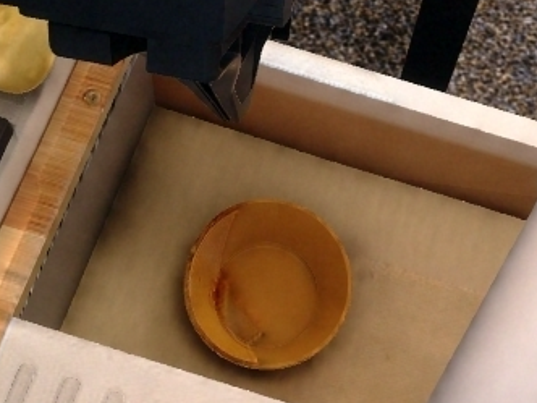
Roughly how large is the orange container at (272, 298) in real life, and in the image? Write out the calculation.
Physical size: about 8.0 cm
Edges: (268, 199), (268, 368)
Apparent size = 368 - 199 = 169 px
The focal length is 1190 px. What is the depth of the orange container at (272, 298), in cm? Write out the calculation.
Distance from the camera = focal length * physical size / apparent size = 1190 * 8.0 / 169 = 56.3 cm
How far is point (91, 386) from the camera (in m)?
0.463
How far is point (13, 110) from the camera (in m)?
0.503
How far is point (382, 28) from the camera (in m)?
1.172
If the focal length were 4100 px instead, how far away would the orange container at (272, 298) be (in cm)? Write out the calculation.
Distance from the camera = focal length * physical size / apparent size = 4100 * 8.0 / 169 = 194.1 cm
